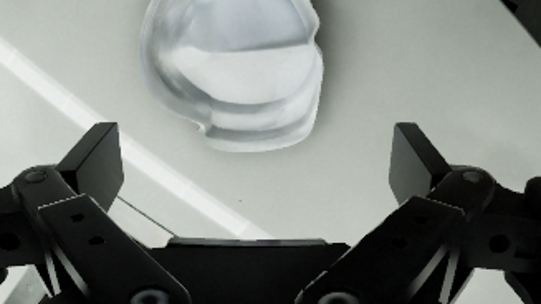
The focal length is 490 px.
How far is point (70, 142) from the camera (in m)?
0.239
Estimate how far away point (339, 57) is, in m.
0.227
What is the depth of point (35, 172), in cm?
10.5
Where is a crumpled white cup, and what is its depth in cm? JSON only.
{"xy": [252, 42], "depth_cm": 20.5}
